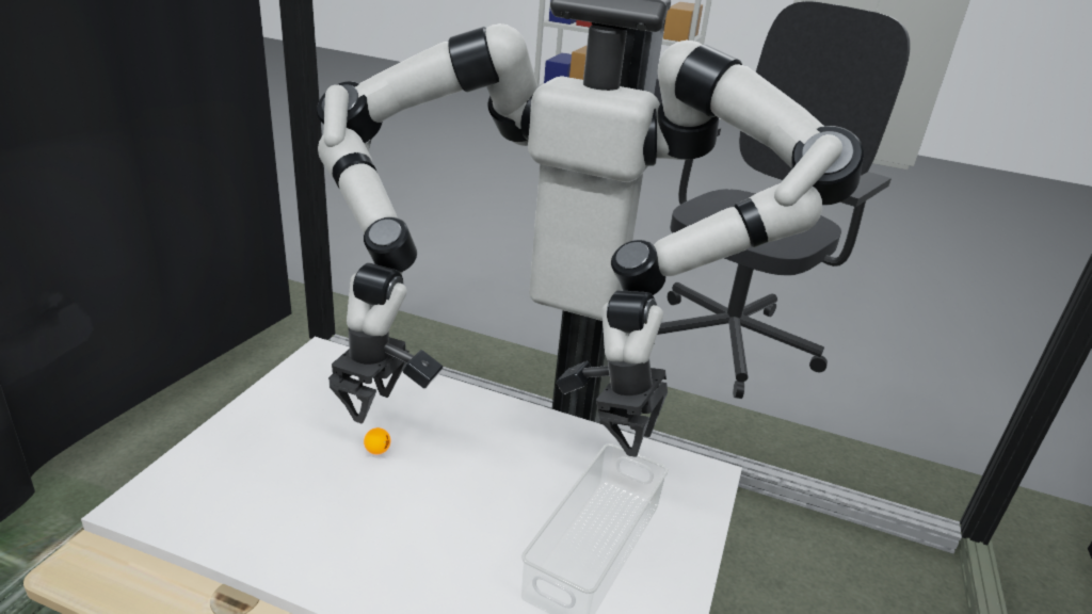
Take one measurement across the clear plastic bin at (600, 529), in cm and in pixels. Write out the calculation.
True size: about 11.9 cm
Opposite edges: (554, 509), (630, 553)
Size in the image = sqrt((630 - 554)^2 + (553 - 509)^2) = 88 px
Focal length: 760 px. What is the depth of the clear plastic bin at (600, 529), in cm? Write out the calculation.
Depth = focal length * true size / size in the image = 760 * 11.9 / 88 = 102.8 cm
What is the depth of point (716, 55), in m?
1.080
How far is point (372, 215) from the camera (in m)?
1.082
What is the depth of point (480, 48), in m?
1.163
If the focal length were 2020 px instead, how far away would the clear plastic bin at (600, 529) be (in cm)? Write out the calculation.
Depth = focal length * true size / size in the image = 2020 * 11.9 / 88 = 273.2 cm
